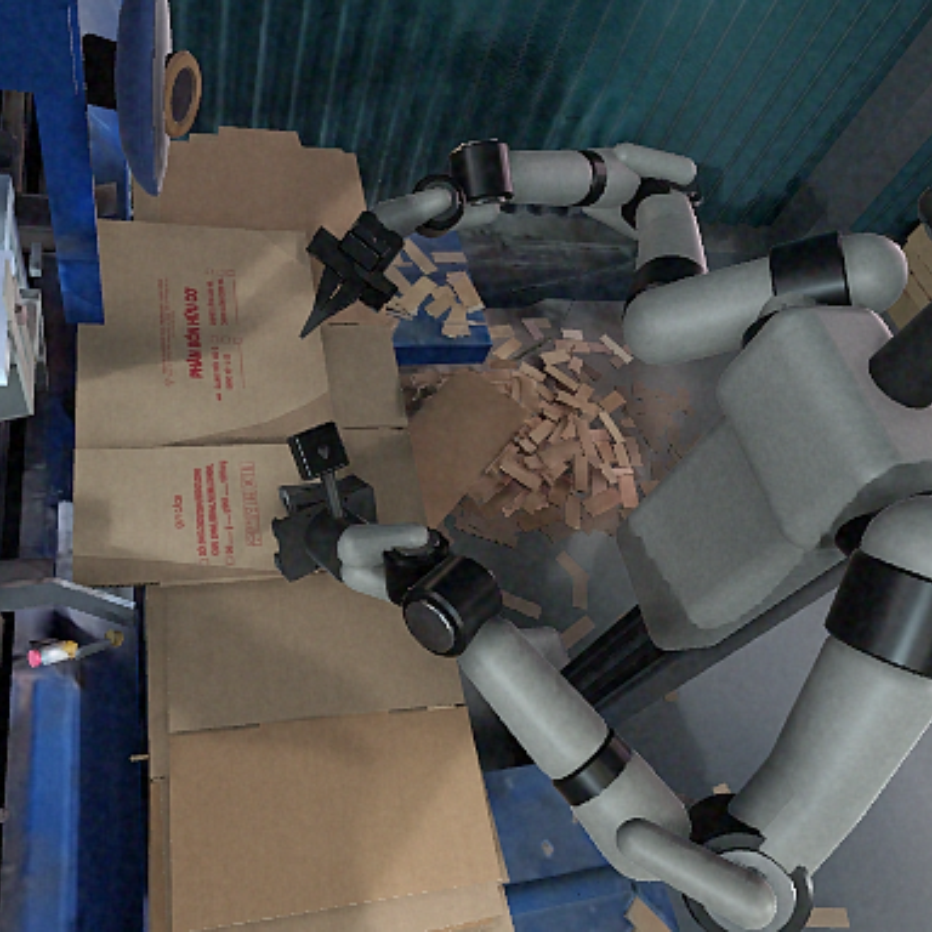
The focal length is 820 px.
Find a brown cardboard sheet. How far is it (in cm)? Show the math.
Position in the image: (307, 651)
Opposite edges: (169, 761), (468, 712)
Span in the image = sqrt((468 - 169)^2 + (761 - 712)^2) = 303 px
Physical span: about 27.1 cm
Depth = focal length * physical span / span in the image = 820 * 27.1 / 303 = 73.3 cm
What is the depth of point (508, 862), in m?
1.352
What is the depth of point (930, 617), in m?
0.526
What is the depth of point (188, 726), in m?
0.712
